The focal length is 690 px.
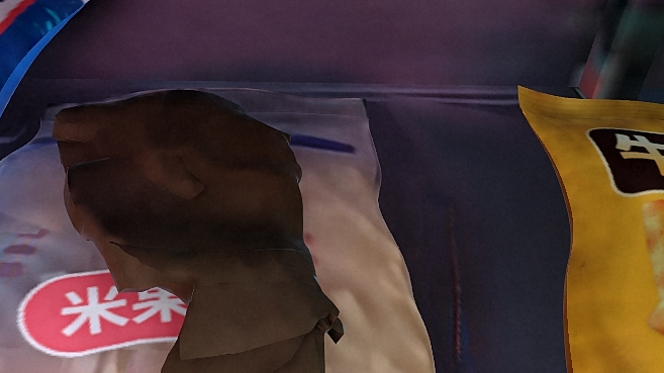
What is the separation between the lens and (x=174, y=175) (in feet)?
0.795

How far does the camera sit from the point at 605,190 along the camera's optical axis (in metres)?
0.260

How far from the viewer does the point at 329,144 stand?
32.9 cm

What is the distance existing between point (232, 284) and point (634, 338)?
123 mm

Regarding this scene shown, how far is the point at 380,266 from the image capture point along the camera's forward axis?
26.4cm

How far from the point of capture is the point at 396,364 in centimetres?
22.4

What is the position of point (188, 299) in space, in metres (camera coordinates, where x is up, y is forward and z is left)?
(-0.035, 0.209, 0.045)

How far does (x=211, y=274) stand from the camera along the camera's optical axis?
202mm

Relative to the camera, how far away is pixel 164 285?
207 mm

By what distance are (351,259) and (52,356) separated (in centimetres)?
11.2

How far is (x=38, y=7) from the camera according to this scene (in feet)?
1.163

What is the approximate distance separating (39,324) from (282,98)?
196 mm

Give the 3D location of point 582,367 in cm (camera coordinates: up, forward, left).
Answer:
(-5.7, 21.9, -7.7)

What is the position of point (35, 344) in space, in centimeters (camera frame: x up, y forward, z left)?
(-4.9, 20.5, 9.3)

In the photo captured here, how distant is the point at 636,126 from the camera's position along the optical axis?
0.947 ft
